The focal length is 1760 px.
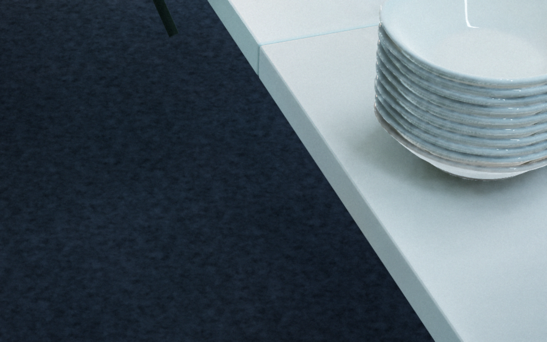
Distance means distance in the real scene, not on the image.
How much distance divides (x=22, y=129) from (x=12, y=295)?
0.353 m

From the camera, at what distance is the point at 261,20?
1239mm

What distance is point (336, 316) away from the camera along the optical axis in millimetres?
2129

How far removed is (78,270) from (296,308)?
0.908 feet

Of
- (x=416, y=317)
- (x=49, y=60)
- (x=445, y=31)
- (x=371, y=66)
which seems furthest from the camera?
(x=49, y=60)

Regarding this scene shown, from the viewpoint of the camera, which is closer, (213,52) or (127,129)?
(127,129)

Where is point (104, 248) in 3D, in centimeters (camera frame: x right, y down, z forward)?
(-21.2, 9.8, 222.0)

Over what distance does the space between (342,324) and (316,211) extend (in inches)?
8.77

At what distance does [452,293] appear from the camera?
3.294 ft

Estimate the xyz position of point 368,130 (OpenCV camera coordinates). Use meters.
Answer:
(0.061, -0.026, 1.133)

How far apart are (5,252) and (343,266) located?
0.423 m

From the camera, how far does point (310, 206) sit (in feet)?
7.561

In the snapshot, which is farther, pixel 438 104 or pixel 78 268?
pixel 78 268

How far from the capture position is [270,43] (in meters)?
1.217

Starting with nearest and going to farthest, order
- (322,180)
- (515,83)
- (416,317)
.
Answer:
(515,83)
(416,317)
(322,180)

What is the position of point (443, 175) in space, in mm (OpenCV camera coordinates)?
(106, 2, 1096)

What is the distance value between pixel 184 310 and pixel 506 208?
1.097m

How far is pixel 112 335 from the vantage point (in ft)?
6.849

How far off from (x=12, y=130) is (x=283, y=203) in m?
0.403

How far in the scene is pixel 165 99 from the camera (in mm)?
2498

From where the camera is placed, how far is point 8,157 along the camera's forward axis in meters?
2.371

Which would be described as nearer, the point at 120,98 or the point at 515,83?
the point at 515,83

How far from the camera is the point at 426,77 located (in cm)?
103.4
